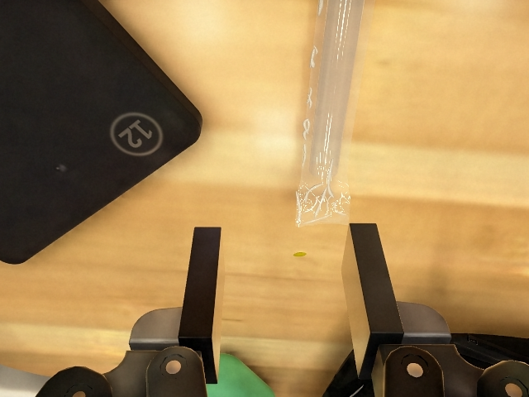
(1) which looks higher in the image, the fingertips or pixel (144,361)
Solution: the fingertips
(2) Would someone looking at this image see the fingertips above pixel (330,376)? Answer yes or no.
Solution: yes
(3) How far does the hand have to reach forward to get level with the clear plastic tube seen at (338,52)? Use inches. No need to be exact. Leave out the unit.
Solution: 2
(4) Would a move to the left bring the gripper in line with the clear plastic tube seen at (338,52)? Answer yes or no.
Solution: no
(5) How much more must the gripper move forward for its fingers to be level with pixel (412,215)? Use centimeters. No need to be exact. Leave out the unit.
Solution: 6
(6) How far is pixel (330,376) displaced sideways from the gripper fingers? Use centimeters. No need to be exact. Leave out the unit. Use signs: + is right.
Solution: 3
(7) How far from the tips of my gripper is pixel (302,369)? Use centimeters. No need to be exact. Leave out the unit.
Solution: 18
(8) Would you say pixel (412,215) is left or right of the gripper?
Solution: right
